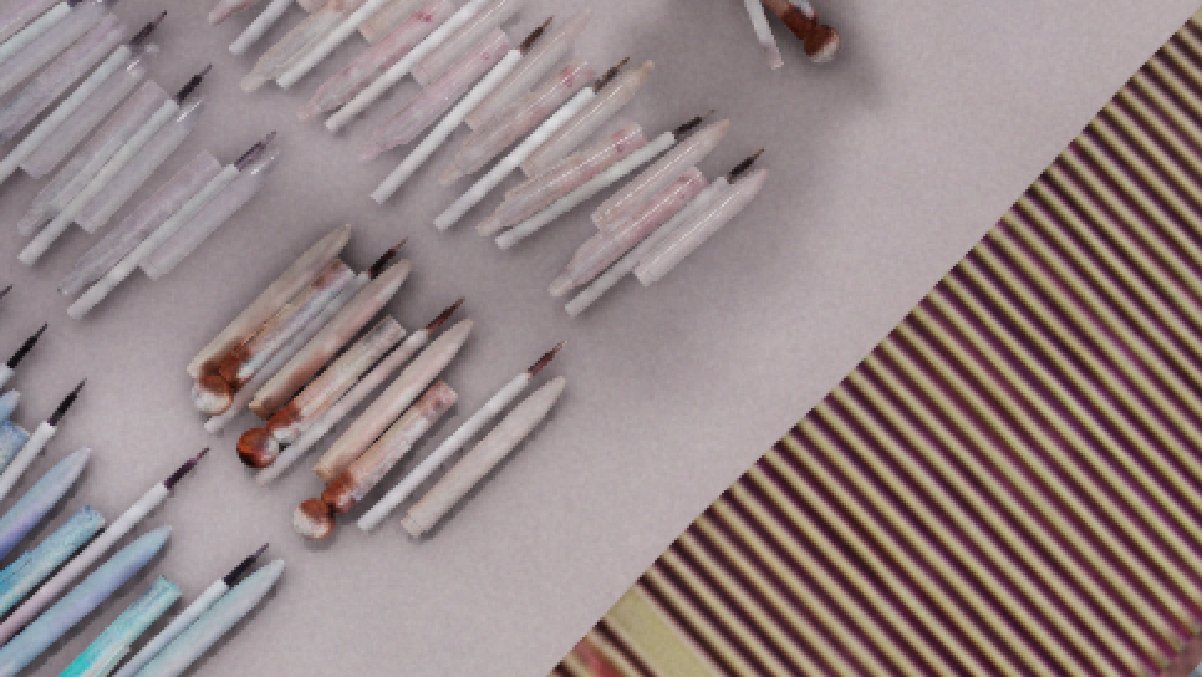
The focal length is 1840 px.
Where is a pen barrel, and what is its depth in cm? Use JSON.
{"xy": [481, 459], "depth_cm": 74.8}
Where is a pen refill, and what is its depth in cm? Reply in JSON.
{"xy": [344, 118], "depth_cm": 77.8}
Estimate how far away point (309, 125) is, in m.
0.781
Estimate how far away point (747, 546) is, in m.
0.765
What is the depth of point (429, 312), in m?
0.770
